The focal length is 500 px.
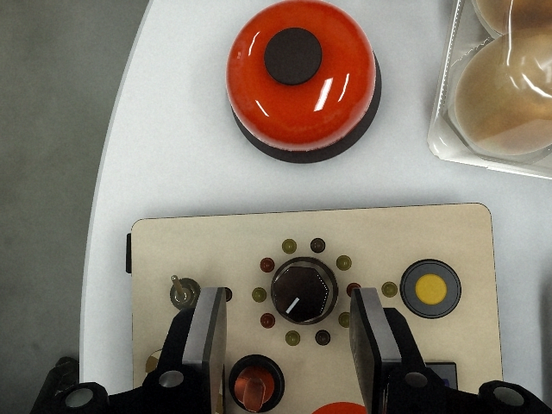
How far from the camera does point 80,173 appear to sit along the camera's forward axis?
3.450ft

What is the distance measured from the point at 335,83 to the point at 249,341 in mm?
110

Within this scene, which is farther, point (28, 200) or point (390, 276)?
point (28, 200)

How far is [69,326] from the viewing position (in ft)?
3.378

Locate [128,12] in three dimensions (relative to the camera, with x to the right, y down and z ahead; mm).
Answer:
(-314, -413, 1062)

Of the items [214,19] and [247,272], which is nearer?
[247,272]

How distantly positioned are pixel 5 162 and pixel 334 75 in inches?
42.24

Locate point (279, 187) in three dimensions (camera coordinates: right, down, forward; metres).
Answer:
(0.002, -0.009, 0.238)

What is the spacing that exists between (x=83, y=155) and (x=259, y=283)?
3.104 feet

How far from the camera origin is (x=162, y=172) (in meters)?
0.248

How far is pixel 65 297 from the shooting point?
103.6cm

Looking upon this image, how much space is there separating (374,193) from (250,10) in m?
0.109

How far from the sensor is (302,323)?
0.198 m

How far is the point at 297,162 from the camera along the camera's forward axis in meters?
0.233

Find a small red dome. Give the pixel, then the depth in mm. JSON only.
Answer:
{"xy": [279, 69], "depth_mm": 196}

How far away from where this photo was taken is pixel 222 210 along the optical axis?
0.241 meters

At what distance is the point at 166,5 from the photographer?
25.4 cm

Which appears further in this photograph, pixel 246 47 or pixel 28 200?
pixel 28 200
